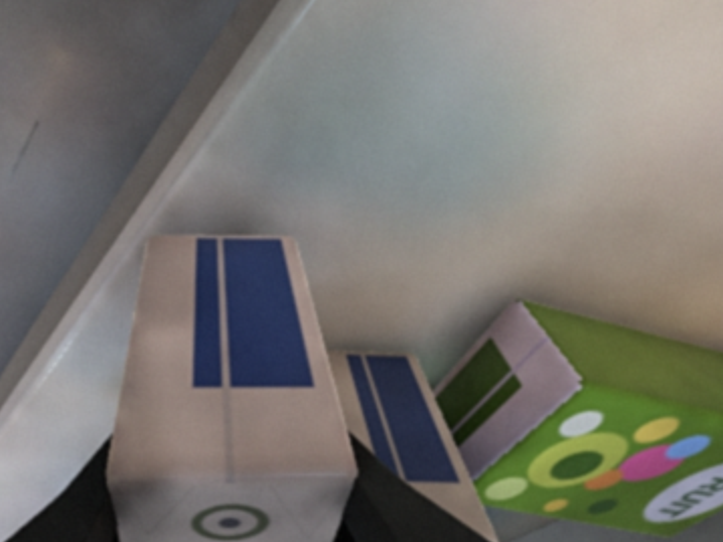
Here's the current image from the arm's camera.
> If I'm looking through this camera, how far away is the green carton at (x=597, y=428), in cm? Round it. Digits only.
17
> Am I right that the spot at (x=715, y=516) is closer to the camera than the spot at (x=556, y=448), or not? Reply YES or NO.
NO
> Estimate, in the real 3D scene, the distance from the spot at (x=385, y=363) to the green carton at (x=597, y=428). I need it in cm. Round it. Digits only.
6
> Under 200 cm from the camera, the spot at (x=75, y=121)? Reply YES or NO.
YES
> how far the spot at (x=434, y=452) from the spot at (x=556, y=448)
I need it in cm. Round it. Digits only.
4
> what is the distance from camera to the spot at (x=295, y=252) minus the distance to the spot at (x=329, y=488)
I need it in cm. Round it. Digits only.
4
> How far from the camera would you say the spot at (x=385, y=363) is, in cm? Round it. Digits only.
18
